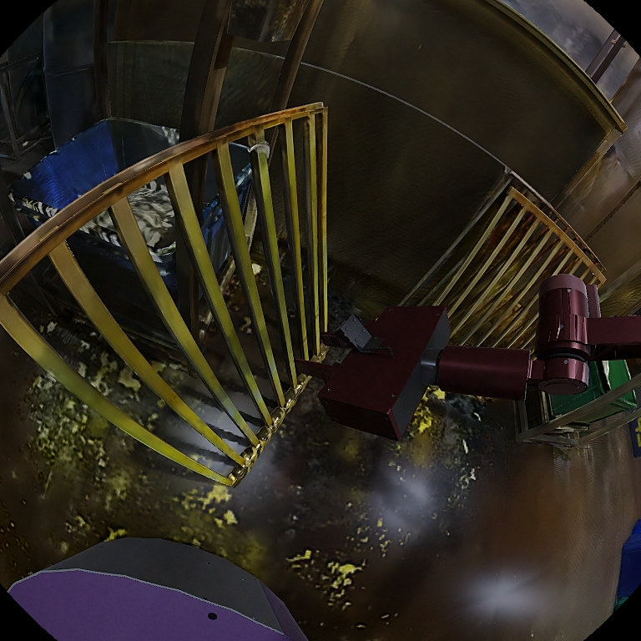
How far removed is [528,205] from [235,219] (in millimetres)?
634

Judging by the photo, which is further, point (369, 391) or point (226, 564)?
point (226, 564)

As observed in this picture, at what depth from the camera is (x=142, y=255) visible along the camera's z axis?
199 mm

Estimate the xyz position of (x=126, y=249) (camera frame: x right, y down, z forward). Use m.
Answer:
(-0.155, -0.057, 0.186)

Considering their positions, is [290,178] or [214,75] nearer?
[214,75]

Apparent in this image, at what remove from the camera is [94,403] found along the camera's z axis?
0.189 meters

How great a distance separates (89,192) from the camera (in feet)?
0.460

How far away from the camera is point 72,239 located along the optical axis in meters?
0.371

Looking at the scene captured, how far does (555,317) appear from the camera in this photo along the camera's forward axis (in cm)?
18.6

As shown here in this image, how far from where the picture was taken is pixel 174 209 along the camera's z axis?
0.219m

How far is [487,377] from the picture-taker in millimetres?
212

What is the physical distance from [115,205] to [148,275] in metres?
0.070

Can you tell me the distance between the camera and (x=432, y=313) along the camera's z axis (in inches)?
12.30

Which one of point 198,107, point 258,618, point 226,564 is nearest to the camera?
point 198,107

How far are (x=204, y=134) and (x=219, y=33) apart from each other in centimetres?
9.7

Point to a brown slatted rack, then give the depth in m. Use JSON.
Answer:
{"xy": [561, 234], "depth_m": 0.518}

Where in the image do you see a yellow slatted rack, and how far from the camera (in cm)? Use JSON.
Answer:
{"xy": [135, 249], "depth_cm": 19.0}

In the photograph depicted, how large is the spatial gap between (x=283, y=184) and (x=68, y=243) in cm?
44.0

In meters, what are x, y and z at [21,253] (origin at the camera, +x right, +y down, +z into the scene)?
(-0.193, -0.043, 0.107)
